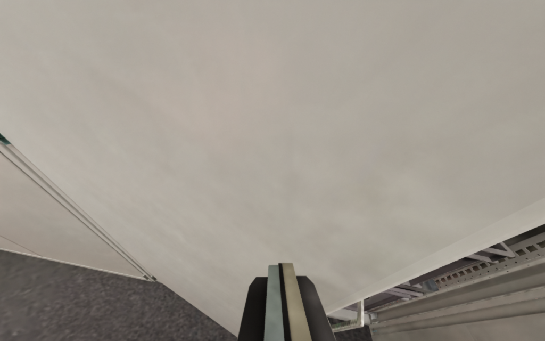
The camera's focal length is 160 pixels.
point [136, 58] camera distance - 0.059 m.
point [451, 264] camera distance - 0.488 m.
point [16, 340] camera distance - 0.712 m.
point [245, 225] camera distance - 0.096 m.
